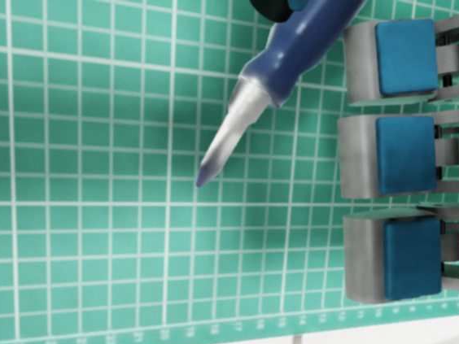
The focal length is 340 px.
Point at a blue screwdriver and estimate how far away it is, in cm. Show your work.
Pixel: (315, 32)
Edge pixels: (245, 64), (288, 98)
Span in the image = sqrt((288 - 245)^2 + (98 - 64)^2) = 55 px
True span ≈ 1.8 cm
Distance from the camera = focal length * true span / span in the image = 340 * 1.8 / 55 = 11.1 cm
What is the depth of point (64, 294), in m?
0.124
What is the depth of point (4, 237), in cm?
11.6
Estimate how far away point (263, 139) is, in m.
0.137
